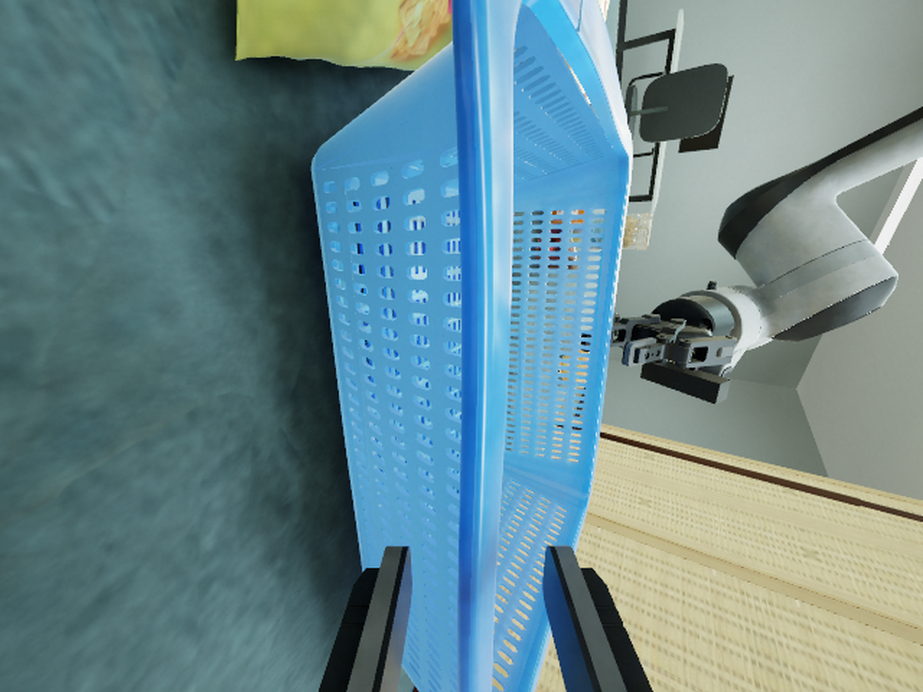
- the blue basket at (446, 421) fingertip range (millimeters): 48
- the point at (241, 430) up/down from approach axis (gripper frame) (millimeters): up by 23
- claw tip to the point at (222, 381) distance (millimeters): 115
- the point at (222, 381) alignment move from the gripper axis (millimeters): left by 96 and up by 45
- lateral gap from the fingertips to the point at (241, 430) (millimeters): left by 94
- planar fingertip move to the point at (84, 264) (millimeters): left by 109 and up by 90
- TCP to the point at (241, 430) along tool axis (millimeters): 46
